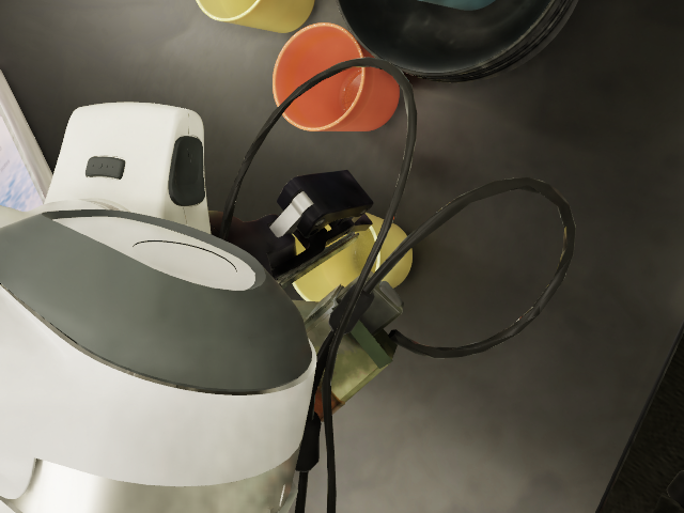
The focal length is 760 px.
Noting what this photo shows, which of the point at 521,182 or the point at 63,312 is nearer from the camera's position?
the point at 63,312

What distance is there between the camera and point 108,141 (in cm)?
33.5

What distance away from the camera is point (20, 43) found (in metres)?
0.83

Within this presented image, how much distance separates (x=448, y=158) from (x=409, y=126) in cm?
32.6

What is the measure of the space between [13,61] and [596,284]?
66.4cm

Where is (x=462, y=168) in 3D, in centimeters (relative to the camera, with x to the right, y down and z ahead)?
(9.2, -6.8, 58.0)

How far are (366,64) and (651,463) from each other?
109.4 cm

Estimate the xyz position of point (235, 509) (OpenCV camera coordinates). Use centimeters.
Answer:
(-3.0, 7.1, 21.1)

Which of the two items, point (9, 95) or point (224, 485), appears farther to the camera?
point (9, 95)

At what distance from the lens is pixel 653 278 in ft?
1.69

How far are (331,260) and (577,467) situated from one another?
0.779 feet

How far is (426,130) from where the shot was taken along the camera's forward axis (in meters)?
0.59

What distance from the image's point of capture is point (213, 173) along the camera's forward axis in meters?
0.70

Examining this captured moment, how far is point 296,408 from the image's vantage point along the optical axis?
222 mm

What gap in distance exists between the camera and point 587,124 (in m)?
0.53

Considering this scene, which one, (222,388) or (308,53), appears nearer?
(222,388)

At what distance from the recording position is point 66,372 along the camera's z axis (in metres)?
0.20
